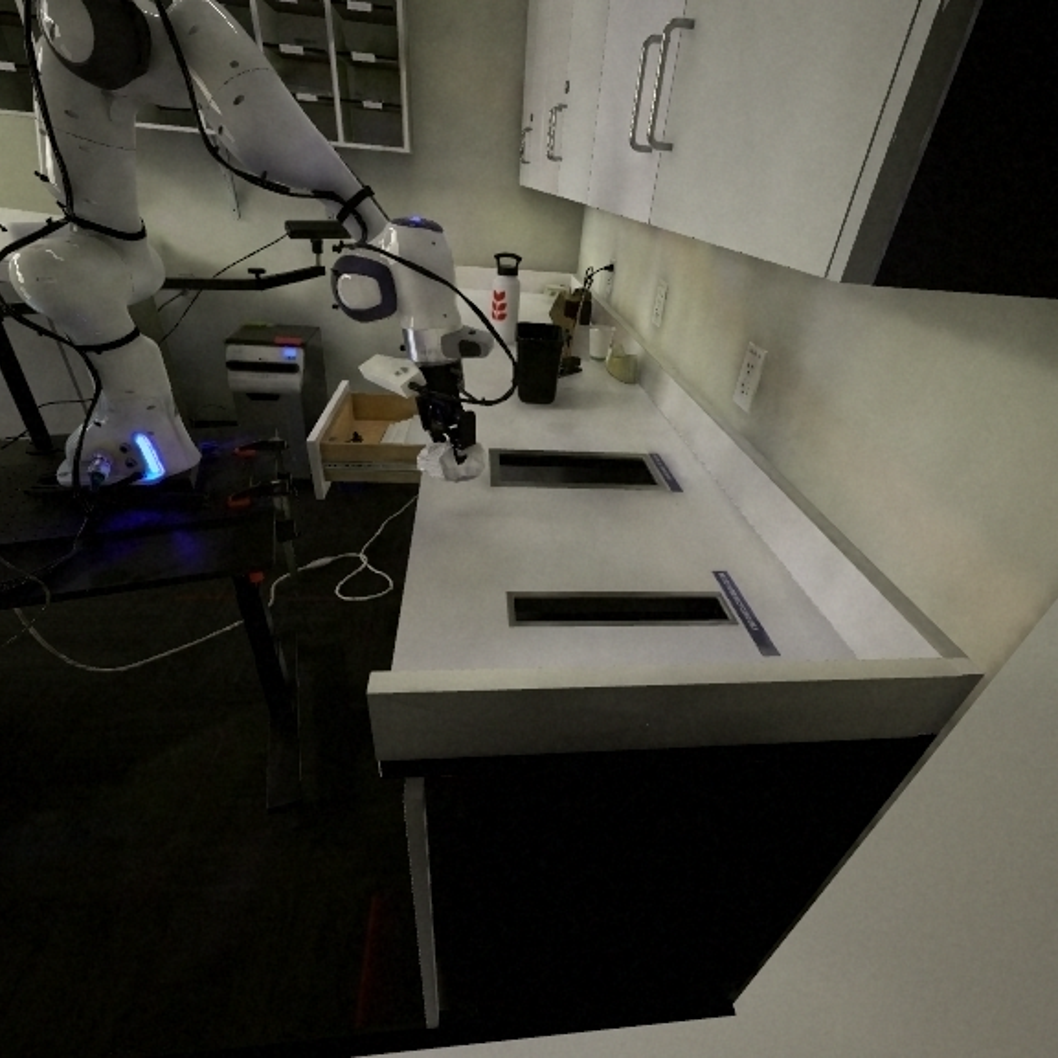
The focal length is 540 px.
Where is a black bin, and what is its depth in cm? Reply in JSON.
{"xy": [539, 359], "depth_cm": 132.9}
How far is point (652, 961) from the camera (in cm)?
93.0
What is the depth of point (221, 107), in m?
0.662
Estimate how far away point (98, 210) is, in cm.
78.0
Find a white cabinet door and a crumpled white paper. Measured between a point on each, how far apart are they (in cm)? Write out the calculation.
White cabinet door: at (777, 142), depth ~ 39.2 cm
Crumpled white paper: at (476, 461), depth ~ 88.7 cm
Difference in the image plane ~ 32.2 cm
Depth difference = 88.7 - 39.2 = 49.5 cm
Distance = sqrt(difference in the image plane**2 + depth difference**2) = sqrt(32.2**2 + 49.5**2) = 59.1 cm
